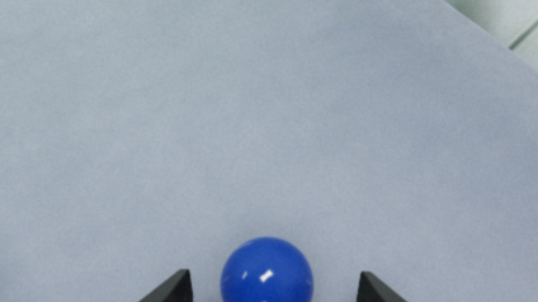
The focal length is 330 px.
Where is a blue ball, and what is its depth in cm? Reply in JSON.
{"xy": [259, 279], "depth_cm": 10.4}
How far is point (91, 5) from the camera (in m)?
0.21
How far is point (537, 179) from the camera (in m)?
0.15
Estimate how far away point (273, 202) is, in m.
0.15
